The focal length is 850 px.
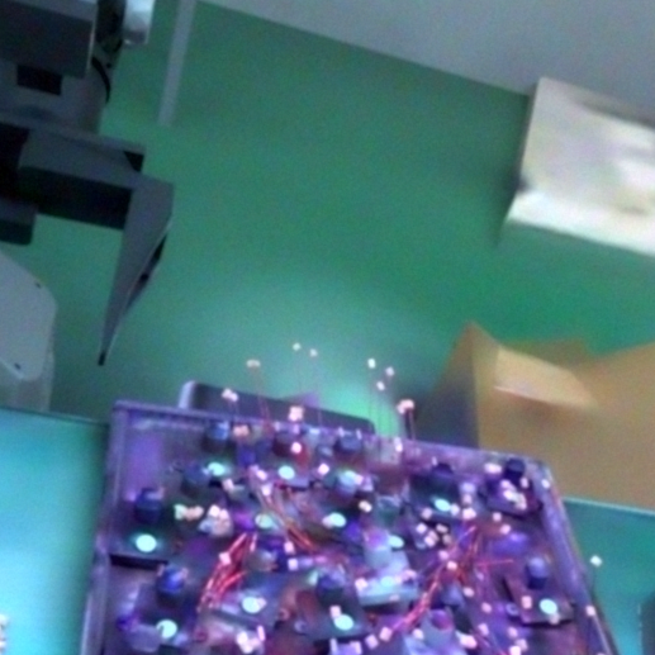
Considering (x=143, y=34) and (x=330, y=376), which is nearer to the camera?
(x=143, y=34)

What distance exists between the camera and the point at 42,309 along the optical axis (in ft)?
3.96

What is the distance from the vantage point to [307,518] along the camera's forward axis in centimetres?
52.2

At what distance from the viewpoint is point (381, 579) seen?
493 millimetres

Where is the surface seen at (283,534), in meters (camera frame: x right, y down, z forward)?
(-0.027, 0.126, 0.510)

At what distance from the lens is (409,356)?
6.616ft

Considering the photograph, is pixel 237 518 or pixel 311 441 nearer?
pixel 237 518

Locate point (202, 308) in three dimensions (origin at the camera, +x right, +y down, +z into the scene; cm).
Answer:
(-28.2, -3.9, 191.3)

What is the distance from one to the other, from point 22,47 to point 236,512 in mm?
285

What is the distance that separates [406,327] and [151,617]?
5.595 feet

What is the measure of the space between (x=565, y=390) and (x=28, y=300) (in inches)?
29.76

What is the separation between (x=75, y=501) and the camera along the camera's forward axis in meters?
0.50

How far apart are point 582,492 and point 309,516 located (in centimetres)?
62.4

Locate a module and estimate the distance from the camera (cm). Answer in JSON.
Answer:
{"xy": [136, 537], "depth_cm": 46.8}

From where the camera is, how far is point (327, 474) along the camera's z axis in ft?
1.82

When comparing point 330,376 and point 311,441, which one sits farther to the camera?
point 330,376

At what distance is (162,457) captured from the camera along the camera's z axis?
539 millimetres

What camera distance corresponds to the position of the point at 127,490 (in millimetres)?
509
